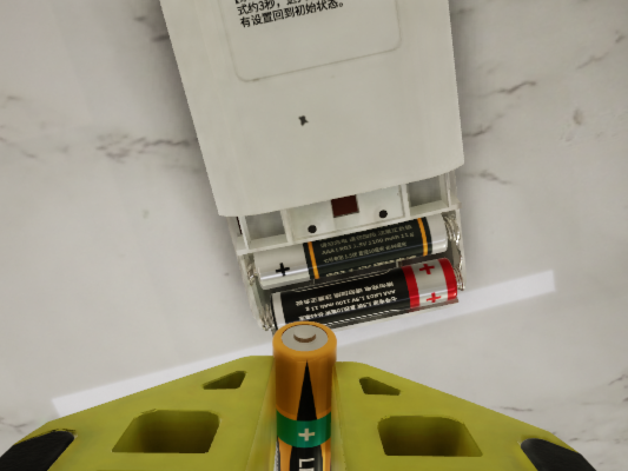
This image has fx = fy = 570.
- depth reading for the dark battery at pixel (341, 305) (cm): 13
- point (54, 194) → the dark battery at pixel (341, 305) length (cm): 7
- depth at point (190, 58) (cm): 11
